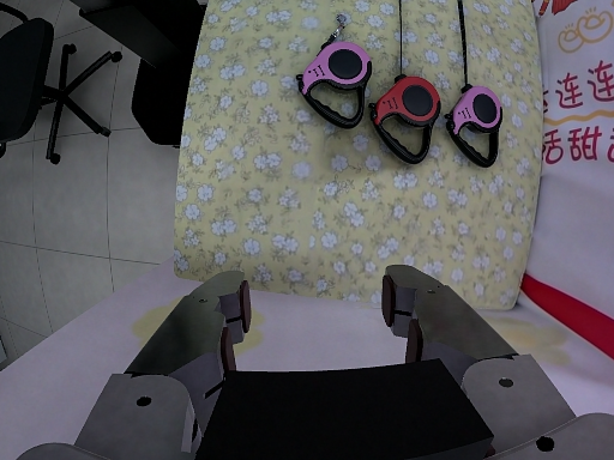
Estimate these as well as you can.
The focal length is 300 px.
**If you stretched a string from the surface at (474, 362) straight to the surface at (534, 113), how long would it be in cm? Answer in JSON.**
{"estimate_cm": 52.6}

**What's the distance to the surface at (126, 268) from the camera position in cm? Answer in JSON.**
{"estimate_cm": 119.7}

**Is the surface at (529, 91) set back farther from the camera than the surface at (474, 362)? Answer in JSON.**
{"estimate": true}

